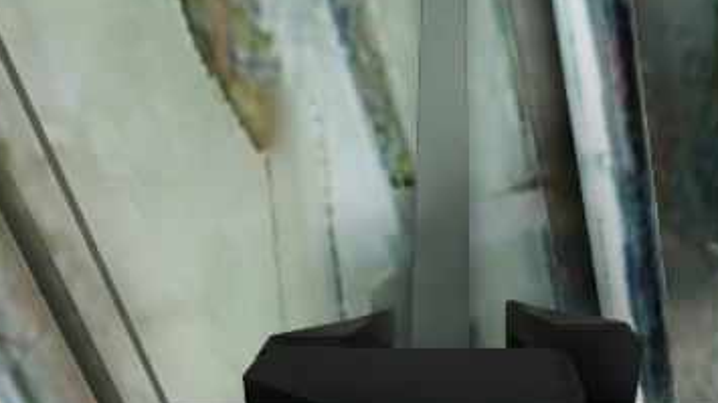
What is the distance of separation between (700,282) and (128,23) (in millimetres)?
246

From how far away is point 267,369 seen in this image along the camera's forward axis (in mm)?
117

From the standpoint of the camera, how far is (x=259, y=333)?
250mm

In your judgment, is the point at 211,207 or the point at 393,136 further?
the point at 211,207

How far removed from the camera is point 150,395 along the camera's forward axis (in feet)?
0.867

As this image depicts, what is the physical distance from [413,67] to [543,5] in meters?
0.051

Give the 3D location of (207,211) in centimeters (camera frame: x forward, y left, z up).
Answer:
(24.0, 6.0, -0.5)

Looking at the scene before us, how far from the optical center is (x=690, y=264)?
0.665 feet

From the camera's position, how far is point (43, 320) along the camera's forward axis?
0.229m

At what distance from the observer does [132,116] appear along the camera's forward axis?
0.236 metres

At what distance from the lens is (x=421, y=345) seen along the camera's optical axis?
230 millimetres

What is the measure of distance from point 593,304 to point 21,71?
243 millimetres

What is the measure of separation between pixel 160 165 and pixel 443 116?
0.383ft

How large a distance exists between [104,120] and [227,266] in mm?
73

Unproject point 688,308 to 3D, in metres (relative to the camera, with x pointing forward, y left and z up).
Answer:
(0.207, -0.139, -0.045)

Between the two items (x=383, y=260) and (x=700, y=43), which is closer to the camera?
(x=700, y=43)

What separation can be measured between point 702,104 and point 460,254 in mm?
108

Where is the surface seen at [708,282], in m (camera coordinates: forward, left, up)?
(0.203, -0.145, -0.033)

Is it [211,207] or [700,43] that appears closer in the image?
[700,43]

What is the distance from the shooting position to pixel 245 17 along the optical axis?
0.710ft

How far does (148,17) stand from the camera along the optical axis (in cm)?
22.4
